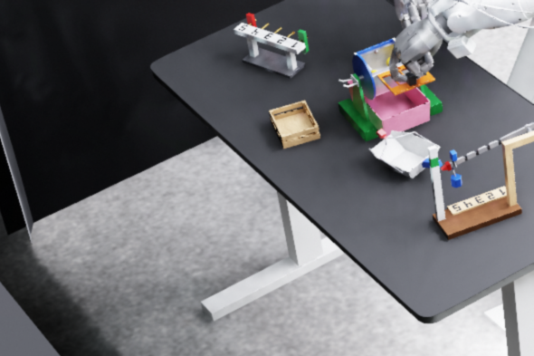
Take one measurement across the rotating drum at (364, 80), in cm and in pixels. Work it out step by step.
Physical span ~ 19.5 cm
Edge pixels: (359, 133), (368, 48)
Span in the image = sqrt((368 - 359)**2 + (133 - 48)**2) = 85 px
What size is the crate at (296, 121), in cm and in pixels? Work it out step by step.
Physical span ~ 9.7 cm
Edge pixels: (274, 130), (314, 118)
Span in the image = sqrt((314 - 274)**2 + (130 - 118)**2) = 42 px
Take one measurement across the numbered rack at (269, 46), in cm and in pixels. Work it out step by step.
Physical span ~ 9.8 cm
Edge pixels: (262, 69), (274, 31)
Span in the image = sqrt((274 - 262)**2 + (69 - 31)**2) = 40 px
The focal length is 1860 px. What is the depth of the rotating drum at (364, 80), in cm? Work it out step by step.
Distance from the camera = focal length * physical span / span in the image = 1860 * 19.5 / 85 = 426.7 cm
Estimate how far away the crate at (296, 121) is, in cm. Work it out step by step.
Distance from the camera = focal length * physical span / span in the image = 1860 * 9.7 / 42 = 429.6 cm
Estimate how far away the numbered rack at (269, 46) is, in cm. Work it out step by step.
Distance from the camera = focal length * physical span / span in the image = 1860 * 9.8 / 40 = 455.7 cm
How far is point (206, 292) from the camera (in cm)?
508.3
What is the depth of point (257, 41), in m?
4.47
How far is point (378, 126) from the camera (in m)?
4.21
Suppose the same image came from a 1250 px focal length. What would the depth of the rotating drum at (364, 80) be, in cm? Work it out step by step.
Distance from the camera = focal length * physical span / span in the image = 1250 * 19.5 / 85 = 286.8 cm
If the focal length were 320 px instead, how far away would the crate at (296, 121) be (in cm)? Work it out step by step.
Distance from the camera = focal length * physical span / span in the image = 320 * 9.7 / 42 = 73.9 cm
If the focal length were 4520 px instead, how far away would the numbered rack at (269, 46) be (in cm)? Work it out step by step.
Distance from the camera = focal length * physical span / span in the image = 4520 * 9.8 / 40 = 1107.4 cm
